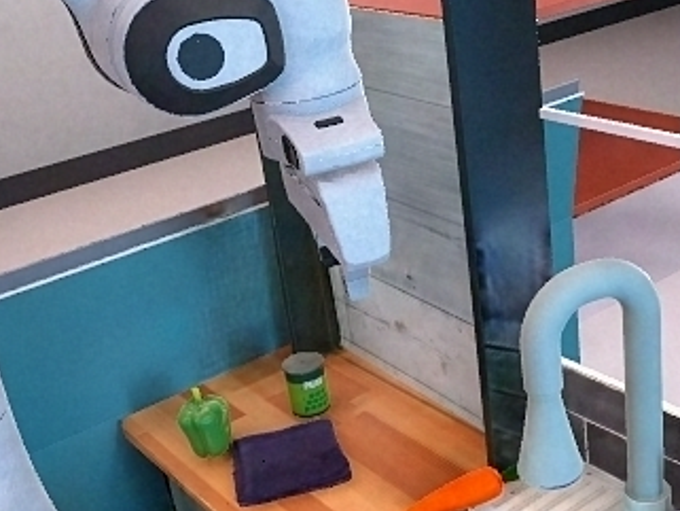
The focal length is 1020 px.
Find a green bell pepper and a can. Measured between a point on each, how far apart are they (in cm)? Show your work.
Green bell pepper: pixel (212, 439), depth ≈ 99.3 cm
Can: pixel (299, 367), depth ≈ 104.6 cm
Offset in the image plane ≈ 10.1 cm
Depth offset = 104.6 - 99.3 = 5.3 cm
Total distance = √(offset in the image plane² + depth offset²) = √(10.1² + 5.3²) = 11.4 cm
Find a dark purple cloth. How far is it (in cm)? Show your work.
Pixel: (310, 456)
Opposite edges: (233, 474), (342, 449)
Apparent size = √((342 - 233)² + (474 - 449)²) = 112 px
Physical size ≈ 10.5 cm
Distance = focal length · physical size / apparent size = 1020 · 10.5 / 112 = 95.6 cm
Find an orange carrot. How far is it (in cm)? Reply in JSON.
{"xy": [479, 486], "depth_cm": 88.5}
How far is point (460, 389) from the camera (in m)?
1.010
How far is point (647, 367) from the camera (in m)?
0.720
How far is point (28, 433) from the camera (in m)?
1.039
